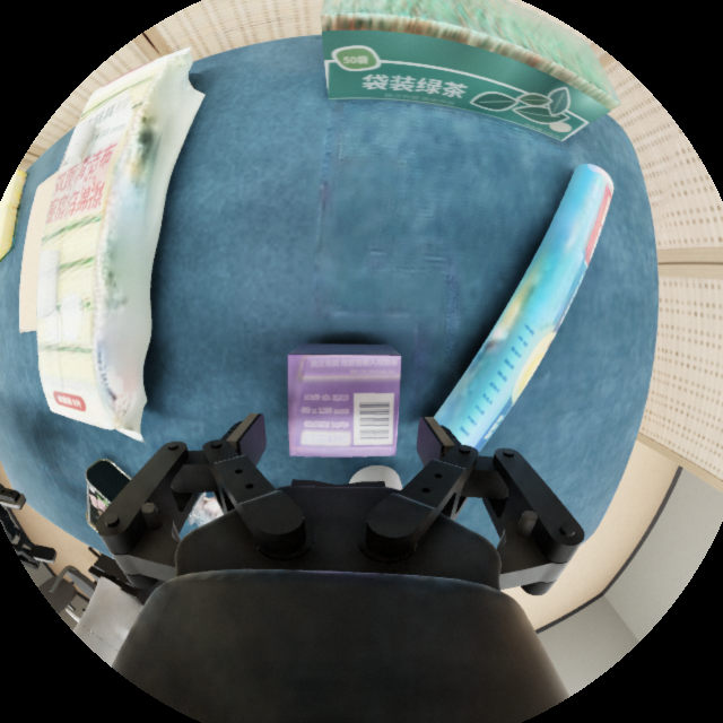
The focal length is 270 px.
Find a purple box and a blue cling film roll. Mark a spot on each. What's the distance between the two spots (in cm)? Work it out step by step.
Purple box: pixel (339, 388), depth ≈ 15.9 cm
Blue cling film roll: pixel (580, 223), depth ≈ 14.6 cm
Difference in the image plane ≈ 22.4 cm
Depth difference = 15.9 − 14.6 = 1.3 cm
Distance = √(difference in the image plane² + depth difference²) = √(22.4² + 1.3²) = 22.4 cm
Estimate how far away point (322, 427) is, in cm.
16.4
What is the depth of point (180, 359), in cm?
19.3
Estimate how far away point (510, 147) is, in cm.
16.9
